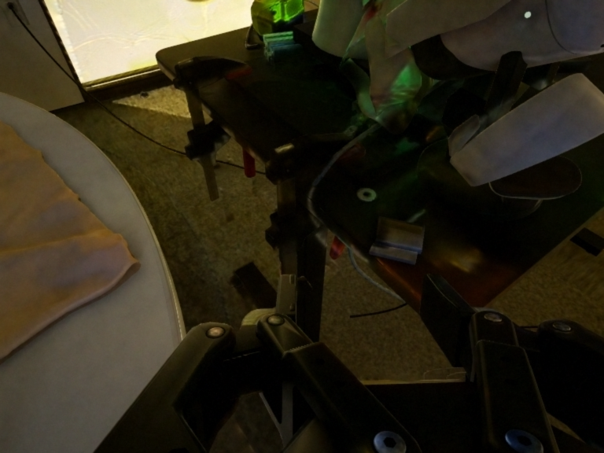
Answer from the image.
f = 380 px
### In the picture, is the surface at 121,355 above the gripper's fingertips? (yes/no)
No.

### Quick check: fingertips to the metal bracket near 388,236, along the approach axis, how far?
156 millimetres.

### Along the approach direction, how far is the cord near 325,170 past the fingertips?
222 millimetres.

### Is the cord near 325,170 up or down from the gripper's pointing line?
Up.

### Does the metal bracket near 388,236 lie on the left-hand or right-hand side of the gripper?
Right.

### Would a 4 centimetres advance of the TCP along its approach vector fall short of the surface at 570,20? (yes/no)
Yes.

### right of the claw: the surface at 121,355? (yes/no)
No.

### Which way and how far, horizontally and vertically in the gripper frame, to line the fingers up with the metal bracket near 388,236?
Right by 56 millimetres, down by 23 millimetres.

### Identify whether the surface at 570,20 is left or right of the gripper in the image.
Right.

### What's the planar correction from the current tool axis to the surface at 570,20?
Right by 124 millimetres, up by 126 millimetres.

